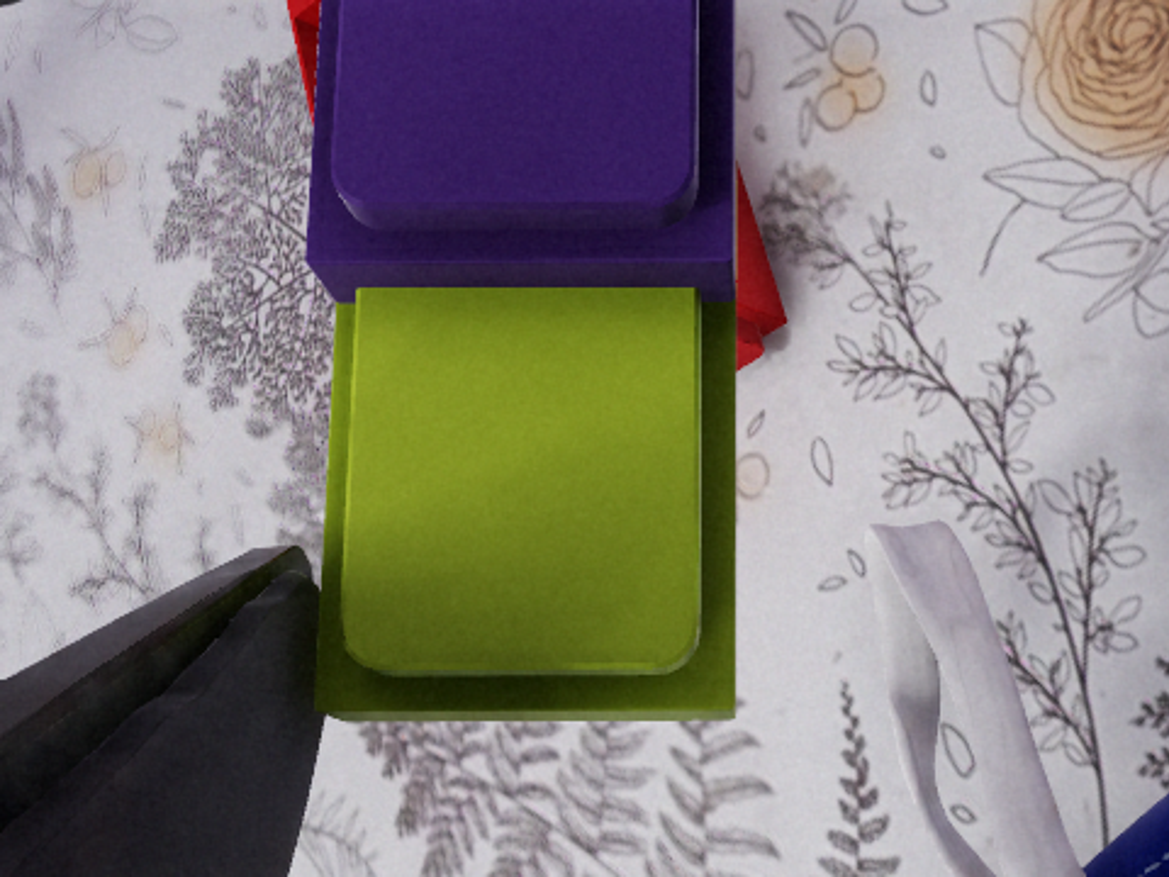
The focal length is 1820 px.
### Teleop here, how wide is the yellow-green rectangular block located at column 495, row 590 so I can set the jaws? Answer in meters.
Around 0.032 m, I'd say.

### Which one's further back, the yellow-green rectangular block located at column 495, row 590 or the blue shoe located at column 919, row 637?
The farther one is the blue shoe.

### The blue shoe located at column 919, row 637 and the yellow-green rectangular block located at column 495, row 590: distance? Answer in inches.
Roughly 4.6 in.

